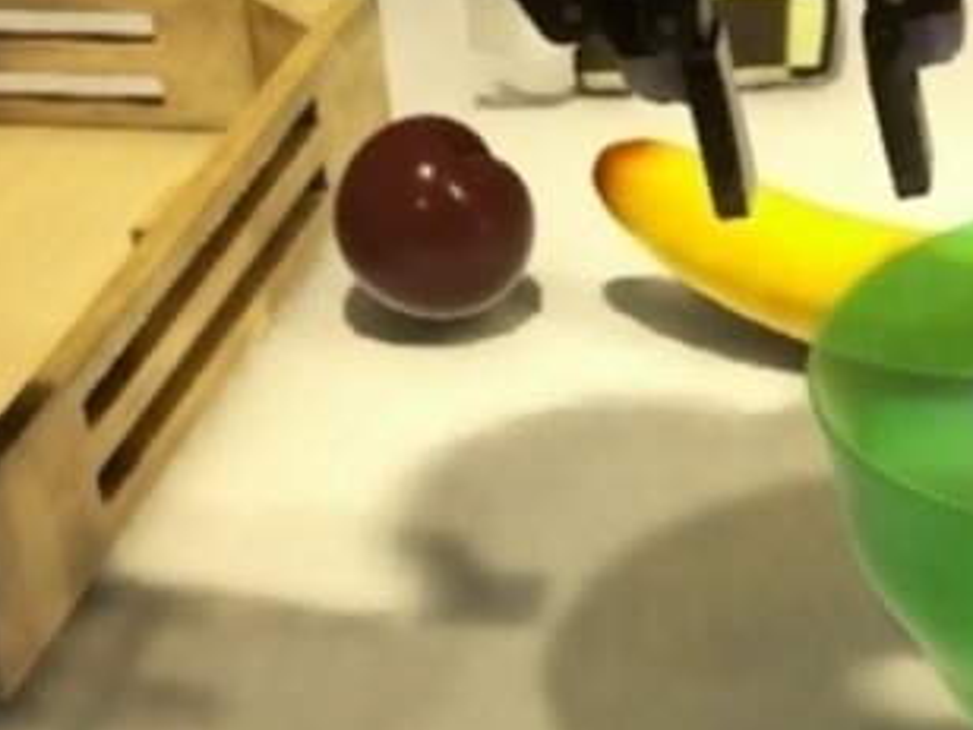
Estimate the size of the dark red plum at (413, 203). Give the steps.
Actual span: about 5.5 cm
Edges: (358, 148), (505, 295)
Apparent span = sqrt((505 - 358)^2 + (295 - 148)^2) = 208 px
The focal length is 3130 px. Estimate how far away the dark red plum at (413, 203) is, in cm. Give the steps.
Depth = focal length * actual span / apparent span = 3130 * 5.5 / 208 = 82.8 cm
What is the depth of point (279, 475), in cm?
78.9
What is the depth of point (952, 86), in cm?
97.6
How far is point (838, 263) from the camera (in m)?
0.80
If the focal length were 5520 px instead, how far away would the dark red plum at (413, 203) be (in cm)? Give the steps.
Depth = focal length * actual span / apparent span = 5520 * 5.5 / 208 = 146.0 cm
